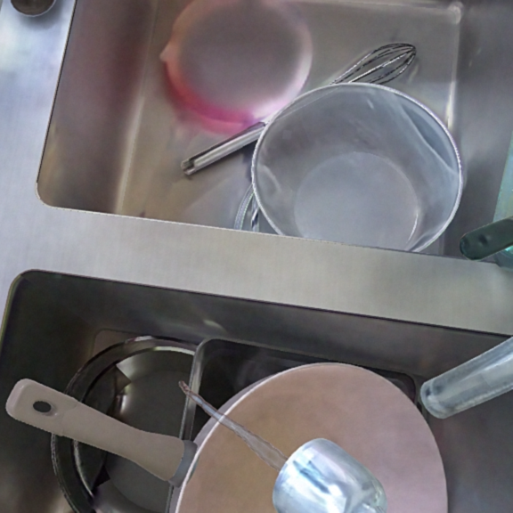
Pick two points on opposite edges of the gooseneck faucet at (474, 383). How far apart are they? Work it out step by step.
Real size ≈ 1.8 cm
Opposite edges: (464, 363), (484, 401)
Size in the image = √((484 - 464)² + (401 - 363)²) = 43 px
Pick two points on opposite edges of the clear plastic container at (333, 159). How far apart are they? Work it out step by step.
Real size ≈ 23.7 cm
Opposite edges: (254, 150), (462, 176)
Size in the image = √((462 - 254)² + (176 - 150)²) = 210 px
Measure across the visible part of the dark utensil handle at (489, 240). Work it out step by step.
Real size ≈ 2.1 cm
Opposite edges: (483, 226), (494, 253)
Size in the image = √((494 - 483)² + (253 - 226)²) = 29 px
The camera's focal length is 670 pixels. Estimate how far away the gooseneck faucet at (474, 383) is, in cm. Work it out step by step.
Distance = focal length · real size / size in the image = 670 · 1.8 / 43 = 28.0 cm
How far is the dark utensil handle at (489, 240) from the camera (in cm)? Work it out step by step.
Distance = focal length · real size / size in the image = 670 · 2.1 / 29 = 48.5 cm
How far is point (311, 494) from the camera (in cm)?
32.6
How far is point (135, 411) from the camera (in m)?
0.788
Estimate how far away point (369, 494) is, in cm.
32.1
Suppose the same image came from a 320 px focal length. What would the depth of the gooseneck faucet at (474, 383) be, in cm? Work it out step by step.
Distance = focal length · real size / size in the image = 320 · 1.8 / 43 = 13.4 cm
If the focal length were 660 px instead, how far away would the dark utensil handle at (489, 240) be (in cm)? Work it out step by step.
Distance = focal length · real size / size in the image = 660 · 2.1 / 29 = 47.8 cm
